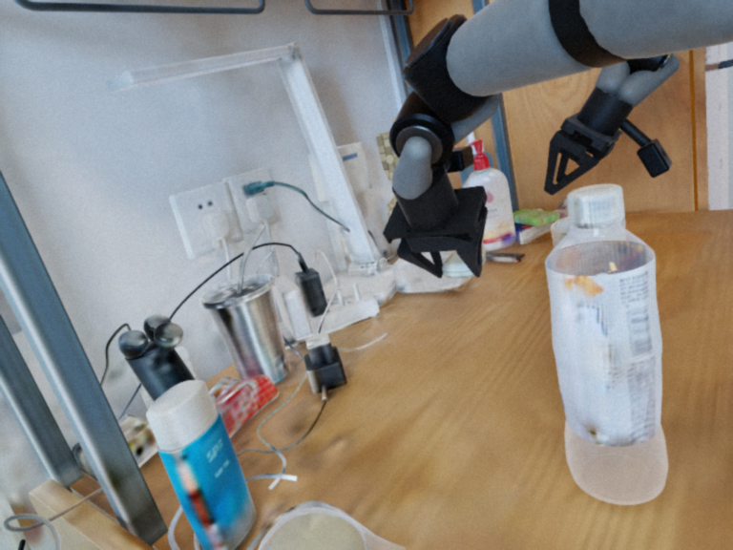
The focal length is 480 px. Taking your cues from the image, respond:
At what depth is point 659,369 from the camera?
0.952 feet

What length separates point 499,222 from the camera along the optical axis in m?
0.841

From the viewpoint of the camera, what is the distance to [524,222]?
868mm

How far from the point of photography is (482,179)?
0.820 m

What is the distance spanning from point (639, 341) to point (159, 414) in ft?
0.978

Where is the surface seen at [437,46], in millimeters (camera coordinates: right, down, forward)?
(52, -167, 354)

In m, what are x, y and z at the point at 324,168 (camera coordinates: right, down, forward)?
(-0.067, -0.167, 0.759)

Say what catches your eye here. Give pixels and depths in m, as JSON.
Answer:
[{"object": "silver metal cup", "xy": [242, 331], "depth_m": 0.548}, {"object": "white desk lamp", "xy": [372, 266], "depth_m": 0.816}, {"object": "clear water bottle", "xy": [632, 454], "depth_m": 0.299}, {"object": "blue bottle", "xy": [216, 487], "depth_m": 0.341}]

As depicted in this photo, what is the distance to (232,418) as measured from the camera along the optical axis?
0.494 metres

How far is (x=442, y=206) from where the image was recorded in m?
0.482

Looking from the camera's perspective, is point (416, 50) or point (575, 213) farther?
point (416, 50)

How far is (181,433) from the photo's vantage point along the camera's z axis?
1.056 feet

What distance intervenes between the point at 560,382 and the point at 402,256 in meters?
0.254

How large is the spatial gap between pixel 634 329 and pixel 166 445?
0.982 feet

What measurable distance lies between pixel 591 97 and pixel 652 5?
505mm

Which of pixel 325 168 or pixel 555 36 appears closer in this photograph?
pixel 555 36

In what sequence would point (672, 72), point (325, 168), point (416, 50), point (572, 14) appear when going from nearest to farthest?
point (572, 14), point (416, 50), point (672, 72), point (325, 168)

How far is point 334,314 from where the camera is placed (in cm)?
68.1
